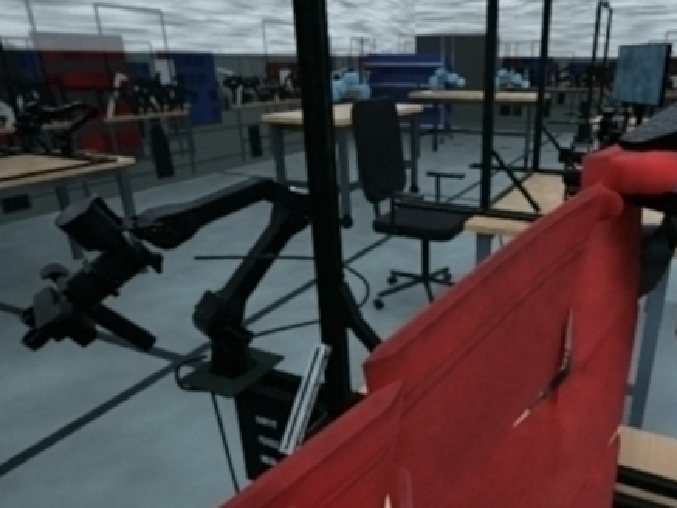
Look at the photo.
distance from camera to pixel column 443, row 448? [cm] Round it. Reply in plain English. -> The distance from the camera to pixel column 443, row 448 is 13 centimeters.
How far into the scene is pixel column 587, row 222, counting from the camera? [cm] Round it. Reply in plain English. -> The depth of pixel column 587, row 222 is 14 centimeters.
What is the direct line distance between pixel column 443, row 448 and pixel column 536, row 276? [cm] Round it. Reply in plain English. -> Going straight from pixel column 443, row 448 to pixel column 536, row 276 covers 5 centimeters.
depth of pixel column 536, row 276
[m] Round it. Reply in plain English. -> Relative to the camera, pixel column 536, row 276 sits at a depth of 0.13 meters.
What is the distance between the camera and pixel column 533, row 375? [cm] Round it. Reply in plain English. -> Pixel column 533, row 375 sits 16 centimeters from the camera.
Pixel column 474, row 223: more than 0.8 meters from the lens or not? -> yes
